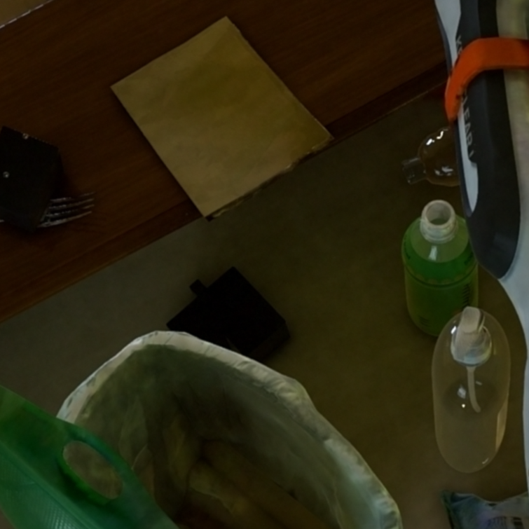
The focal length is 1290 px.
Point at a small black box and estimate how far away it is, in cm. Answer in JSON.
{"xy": [36, 170], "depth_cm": 114.5}
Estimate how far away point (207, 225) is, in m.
1.329
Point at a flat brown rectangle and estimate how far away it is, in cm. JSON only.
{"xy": [195, 122], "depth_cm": 119.0}
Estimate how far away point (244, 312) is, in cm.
123.9
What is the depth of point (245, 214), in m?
1.329
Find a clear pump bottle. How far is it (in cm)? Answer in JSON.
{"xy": [473, 390], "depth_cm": 101.6}
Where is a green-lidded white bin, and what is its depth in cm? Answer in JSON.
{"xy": [71, 517], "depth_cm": 79.4}
